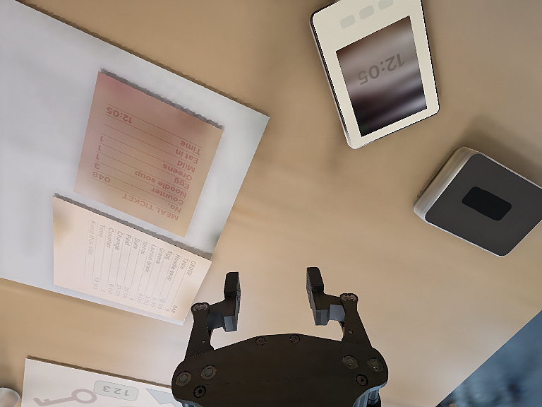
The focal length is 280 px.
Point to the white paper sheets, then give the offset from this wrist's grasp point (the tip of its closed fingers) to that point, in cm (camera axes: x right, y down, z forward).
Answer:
(36, 106), offset (-15.2, -11.4, -0.3)

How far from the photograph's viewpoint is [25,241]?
0.220m

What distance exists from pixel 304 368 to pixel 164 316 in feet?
0.608

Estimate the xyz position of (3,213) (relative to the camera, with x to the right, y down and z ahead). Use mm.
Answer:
(-200, 7, 210)

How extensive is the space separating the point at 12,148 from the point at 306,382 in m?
0.232

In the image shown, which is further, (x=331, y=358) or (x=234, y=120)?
(x=234, y=120)

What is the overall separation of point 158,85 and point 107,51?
1.30 inches

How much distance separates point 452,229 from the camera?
215mm

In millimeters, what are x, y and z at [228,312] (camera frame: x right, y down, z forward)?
(-24, 60, 155)

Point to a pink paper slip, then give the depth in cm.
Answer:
[157, 158], 19.5 cm

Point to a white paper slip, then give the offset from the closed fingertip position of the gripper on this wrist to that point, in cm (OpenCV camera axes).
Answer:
[168,280], offset (-8.9, 1.4, 5.7)

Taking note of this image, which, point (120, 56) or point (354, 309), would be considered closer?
point (354, 309)

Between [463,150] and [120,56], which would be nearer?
[120,56]

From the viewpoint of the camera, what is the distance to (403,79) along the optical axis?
0.178m

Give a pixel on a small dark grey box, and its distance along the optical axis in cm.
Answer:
(505, 197), 20.5 cm

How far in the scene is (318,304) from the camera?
15.8 cm

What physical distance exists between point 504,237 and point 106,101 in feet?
1.000

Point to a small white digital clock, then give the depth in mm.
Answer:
(377, 54), 171 mm

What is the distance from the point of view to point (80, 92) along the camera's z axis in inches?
6.99

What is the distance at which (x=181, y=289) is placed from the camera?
244mm

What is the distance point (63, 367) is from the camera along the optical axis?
0.928ft

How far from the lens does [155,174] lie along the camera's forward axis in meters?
0.200
